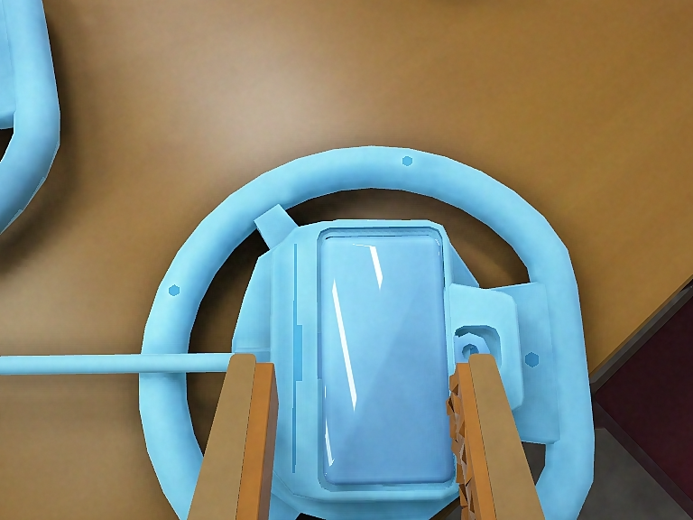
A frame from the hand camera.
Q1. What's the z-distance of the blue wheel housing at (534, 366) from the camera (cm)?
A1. 14.6 centimetres

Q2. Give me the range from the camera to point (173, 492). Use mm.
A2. 138 millimetres

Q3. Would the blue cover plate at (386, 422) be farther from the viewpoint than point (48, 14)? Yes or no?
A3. no

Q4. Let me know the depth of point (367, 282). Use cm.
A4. 13.5 centimetres

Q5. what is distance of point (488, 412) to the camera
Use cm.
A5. 10.4 centimetres

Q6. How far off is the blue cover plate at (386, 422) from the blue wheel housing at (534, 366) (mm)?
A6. 39 millimetres

